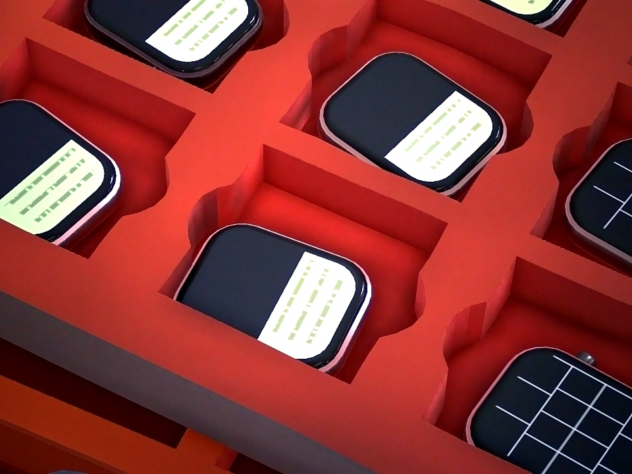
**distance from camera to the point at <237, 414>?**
Maybe 0.47 metres.

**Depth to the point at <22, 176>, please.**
Close to 0.52 metres.

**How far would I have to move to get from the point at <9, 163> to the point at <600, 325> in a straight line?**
approx 0.18 metres

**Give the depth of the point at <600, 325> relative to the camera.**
It's about 0.50 metres away.

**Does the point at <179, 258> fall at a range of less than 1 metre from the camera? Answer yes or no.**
yes

